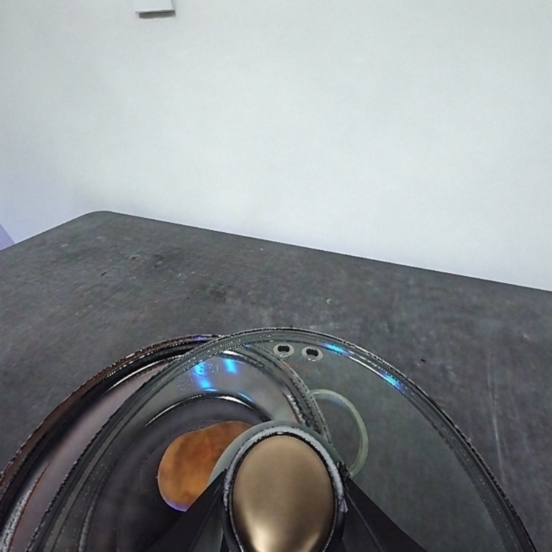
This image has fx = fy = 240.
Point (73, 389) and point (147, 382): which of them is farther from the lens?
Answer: point (73, 389)
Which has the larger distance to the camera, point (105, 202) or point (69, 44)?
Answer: point (105, 202)
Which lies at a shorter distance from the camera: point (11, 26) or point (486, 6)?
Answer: point (486, 6)
